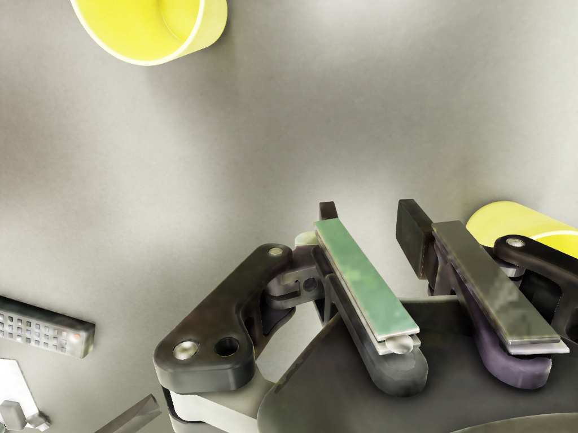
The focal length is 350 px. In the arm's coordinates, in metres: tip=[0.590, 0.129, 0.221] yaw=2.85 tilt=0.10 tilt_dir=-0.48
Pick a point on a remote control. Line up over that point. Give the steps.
Remote control: pixel (79, 340)
Spot straight below the gripper: (351, 154)
Error right in the picture ≈ -0.300 m
Error up in the picture ≈ -0.204 m
Picture right, in the arm's axes = (cos(yaw), sin(yaw)) = (cos(2.85), sin(2.85)) = (-0.958, 0.287)
Picture up, in the arm's axes = (-sin(yaw), cos(yaw)) = (-0.287, -0.958)
Move = error right × picture right + error up × picture up = -0.300 × (-0.958, 0.287) + (-0.204) × (-0.287, -0.958) = (0.346, 0.109) m
Target = tip + move = (0.590, 0.129) + (0.346, 0.109) = (0.936, 0.238) m
Distance to move = √(0.346² + 0.109²) = 0.363 m
Lined up before the move (within 0.02 m)? 0.363 ≥ 0.02, so no
